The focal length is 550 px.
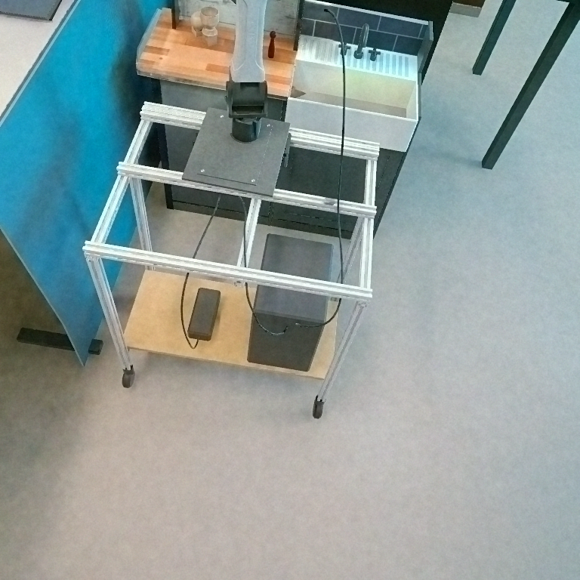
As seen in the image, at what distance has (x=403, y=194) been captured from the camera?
2009mm

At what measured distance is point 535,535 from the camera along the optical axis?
55.27 inches

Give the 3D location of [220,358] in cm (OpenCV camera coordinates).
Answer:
(-17.5, 17.3, 138.2)

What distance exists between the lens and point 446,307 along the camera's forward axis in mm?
1757

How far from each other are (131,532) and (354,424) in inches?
24.69

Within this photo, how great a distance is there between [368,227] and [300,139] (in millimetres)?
264

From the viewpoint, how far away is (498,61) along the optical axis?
2.548 m

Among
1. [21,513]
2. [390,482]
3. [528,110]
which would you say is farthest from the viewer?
[528,110]

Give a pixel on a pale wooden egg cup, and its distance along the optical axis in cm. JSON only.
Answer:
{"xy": [206, 14], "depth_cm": 143.0}

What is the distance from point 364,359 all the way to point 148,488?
69.1cm

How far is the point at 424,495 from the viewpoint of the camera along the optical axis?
142.6 centimetres

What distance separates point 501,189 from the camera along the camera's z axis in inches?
82.00

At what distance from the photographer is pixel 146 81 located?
5.473 ft

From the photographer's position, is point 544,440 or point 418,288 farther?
point 418,288

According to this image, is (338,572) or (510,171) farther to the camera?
(510,171)

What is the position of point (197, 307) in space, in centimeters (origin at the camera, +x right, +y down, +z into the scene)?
(-23.9, 4.6, 141.1)

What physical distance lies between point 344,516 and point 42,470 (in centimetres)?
75.9

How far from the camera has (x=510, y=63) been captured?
8.375 feet
